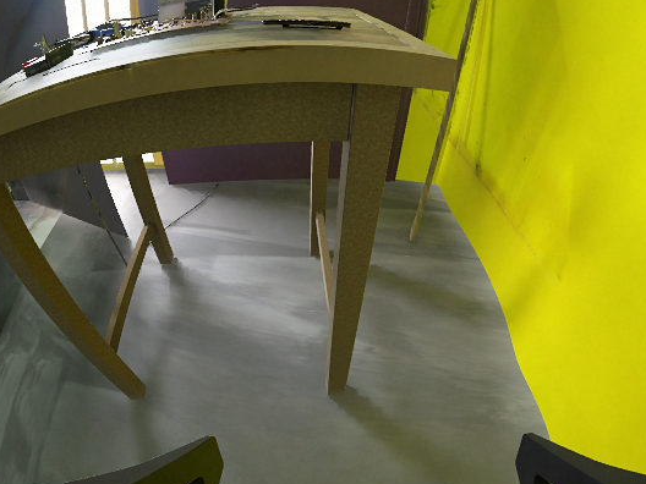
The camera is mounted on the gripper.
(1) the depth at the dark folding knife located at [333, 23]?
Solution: ~29.9 centimetres
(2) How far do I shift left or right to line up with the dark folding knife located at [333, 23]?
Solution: left: 3.9 centimetres
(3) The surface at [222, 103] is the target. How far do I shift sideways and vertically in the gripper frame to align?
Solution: left: 14.2 centimetres, up: 17.3 centimetres
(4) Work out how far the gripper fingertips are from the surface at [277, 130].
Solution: ~30.9 centimetres
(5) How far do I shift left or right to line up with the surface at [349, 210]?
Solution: left: 2.5 centimetres
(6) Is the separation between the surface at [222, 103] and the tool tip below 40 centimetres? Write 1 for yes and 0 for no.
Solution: 1
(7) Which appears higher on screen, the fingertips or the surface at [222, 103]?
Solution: the surface at [222, 103]
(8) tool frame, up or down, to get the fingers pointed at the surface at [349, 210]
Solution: up
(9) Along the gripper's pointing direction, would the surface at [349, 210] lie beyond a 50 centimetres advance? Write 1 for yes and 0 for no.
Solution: 0
